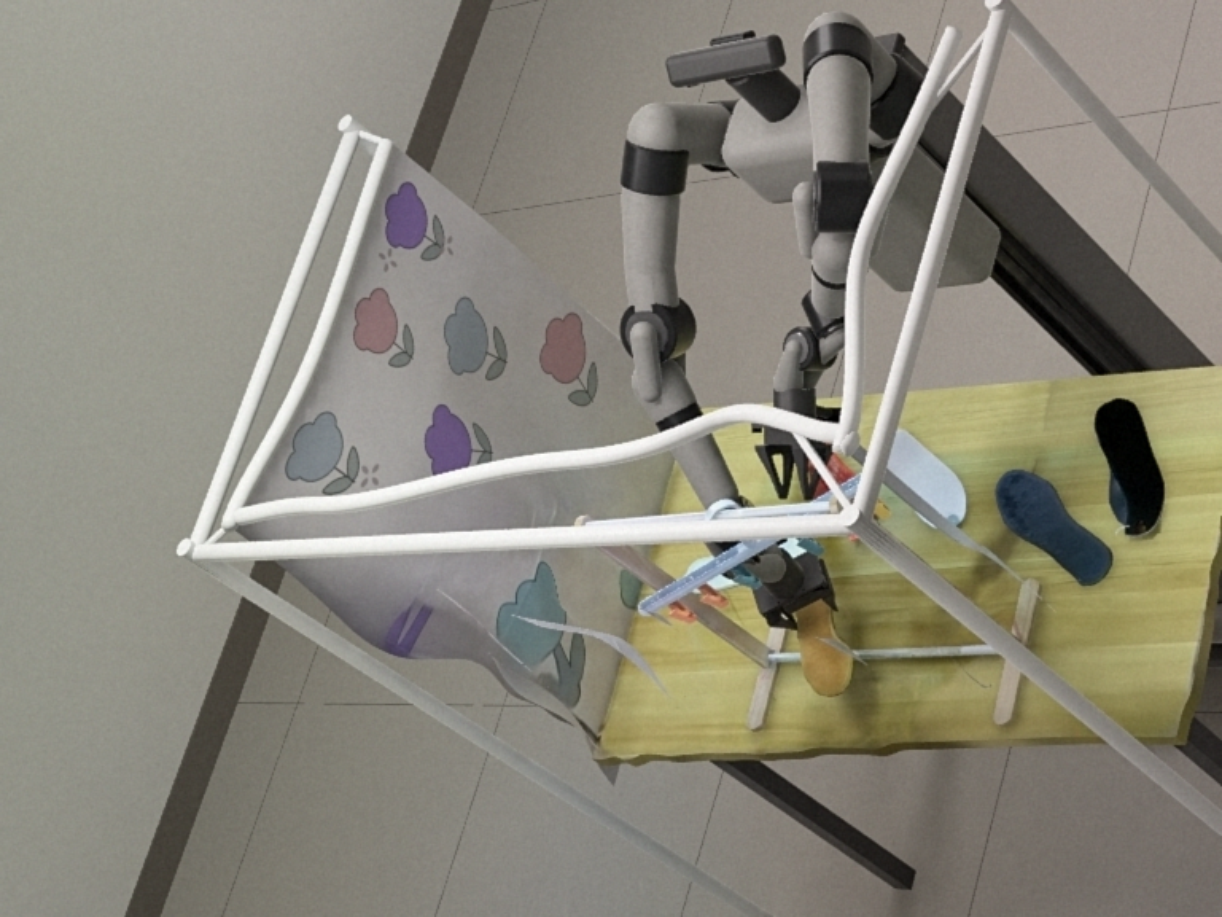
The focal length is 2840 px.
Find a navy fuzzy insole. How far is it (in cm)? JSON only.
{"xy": [1044, 527], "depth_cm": 389.0}
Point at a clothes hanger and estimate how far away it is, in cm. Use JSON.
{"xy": [748, 548], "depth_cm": 371.0}
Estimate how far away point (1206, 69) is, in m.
5.179
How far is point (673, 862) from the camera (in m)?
4.429
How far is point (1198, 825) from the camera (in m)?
4.405
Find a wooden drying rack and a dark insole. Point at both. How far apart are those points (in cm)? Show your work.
Wooden drying rack: pixel (769, 653), depth ≈ 407.7 cm
Dark insole: pixel (1127, 476), depth ≈ 383.8 cm
Difference across the image ≈ 53.5 cm
Depth difference = 407.7 - 383.8 = 23.9 cm
Total distance = sqrt(difference across the image^2 + depth difference^2) = sqrt(53.5^2 + 23.9^2) = 58.6 cm
